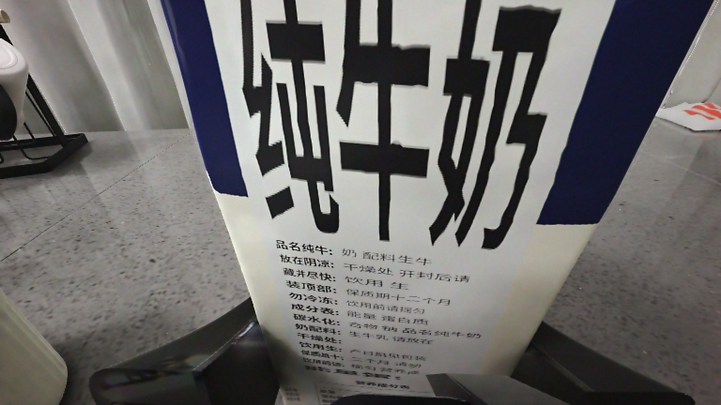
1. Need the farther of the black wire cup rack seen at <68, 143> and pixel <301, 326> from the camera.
The black wire cup rack seen at <68, 143>
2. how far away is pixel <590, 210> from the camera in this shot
1.9 in
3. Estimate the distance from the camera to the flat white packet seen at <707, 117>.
18.6 in
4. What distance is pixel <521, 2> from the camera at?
1.4 in
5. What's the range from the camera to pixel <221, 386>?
2.4 in
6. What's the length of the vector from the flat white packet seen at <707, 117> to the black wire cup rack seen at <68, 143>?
39.0 in
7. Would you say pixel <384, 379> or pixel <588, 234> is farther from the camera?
Pixel <384, 379>
